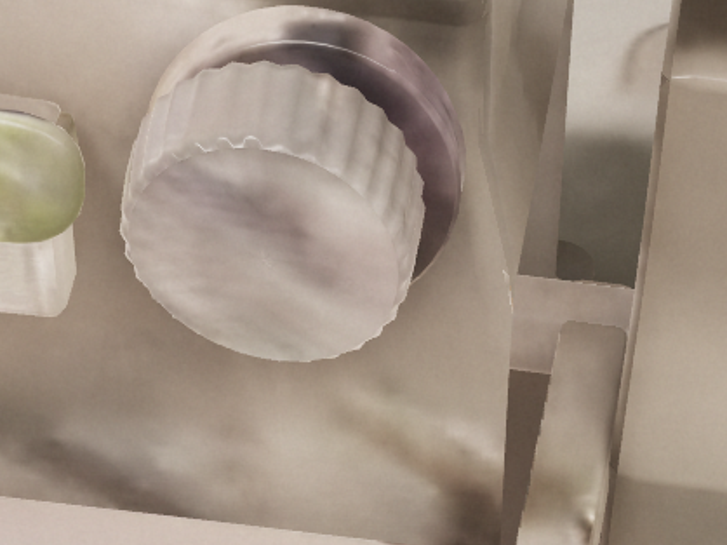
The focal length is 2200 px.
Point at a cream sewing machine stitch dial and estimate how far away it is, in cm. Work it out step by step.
Pixel: (303, 267)
Edges: (125, 172), (417, 245)
Size in the image = sqrt((417 - 125)^2 + (245 - 172)^2) = 301 px
Physical size: about 4.1 cm
Depth = focal length * physical size / size in the image = 2200 * 4.1 / 301 = 30.0 cm
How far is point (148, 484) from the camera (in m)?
0.363
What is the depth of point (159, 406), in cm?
35.1
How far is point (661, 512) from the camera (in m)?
0.362
